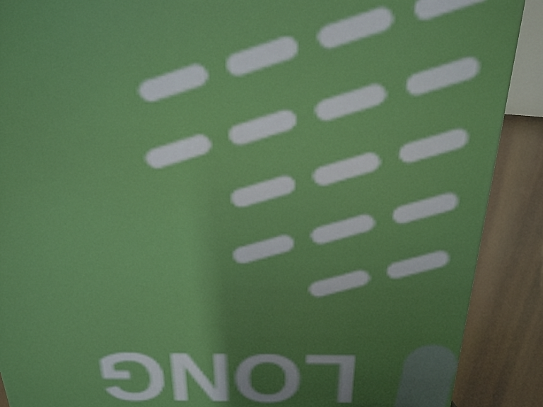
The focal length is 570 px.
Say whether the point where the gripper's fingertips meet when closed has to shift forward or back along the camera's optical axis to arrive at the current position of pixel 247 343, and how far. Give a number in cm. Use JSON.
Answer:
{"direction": "back", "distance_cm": 3.8}

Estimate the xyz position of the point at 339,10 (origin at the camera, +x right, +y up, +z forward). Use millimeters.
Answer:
(8, 22, 67)

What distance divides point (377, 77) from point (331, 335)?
0.040 m

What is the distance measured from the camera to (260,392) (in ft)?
0.304

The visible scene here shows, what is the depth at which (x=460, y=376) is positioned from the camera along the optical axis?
0.790 feet

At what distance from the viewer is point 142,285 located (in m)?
0.084

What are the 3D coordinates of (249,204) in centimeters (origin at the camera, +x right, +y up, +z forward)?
(-0.3, 0.0, 7.8)

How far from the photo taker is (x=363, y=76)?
0.230 ft

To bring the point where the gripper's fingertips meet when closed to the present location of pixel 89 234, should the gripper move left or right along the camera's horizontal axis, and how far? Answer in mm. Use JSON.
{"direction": "left", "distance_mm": 19}

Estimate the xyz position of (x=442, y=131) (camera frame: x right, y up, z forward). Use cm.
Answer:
(2.2, 0.9, 7.3)

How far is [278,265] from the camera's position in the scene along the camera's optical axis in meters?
0.082

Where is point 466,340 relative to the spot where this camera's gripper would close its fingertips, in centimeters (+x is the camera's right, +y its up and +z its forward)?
(8.6, -1.7, 10.6)

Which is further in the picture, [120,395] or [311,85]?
[120,395]

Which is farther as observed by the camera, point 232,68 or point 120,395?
point 120,395

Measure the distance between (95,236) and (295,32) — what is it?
0.129 ft

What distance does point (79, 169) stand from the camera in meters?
0.076

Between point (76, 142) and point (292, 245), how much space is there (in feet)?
0.106

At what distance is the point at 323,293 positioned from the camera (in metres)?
0.084

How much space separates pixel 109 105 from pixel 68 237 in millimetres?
21

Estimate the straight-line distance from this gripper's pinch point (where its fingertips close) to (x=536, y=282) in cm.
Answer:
14.4

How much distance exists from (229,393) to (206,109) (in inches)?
1.87

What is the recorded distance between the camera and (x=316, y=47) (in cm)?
6.9

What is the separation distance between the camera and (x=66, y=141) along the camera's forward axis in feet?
0.244

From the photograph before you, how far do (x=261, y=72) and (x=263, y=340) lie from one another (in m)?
0.041
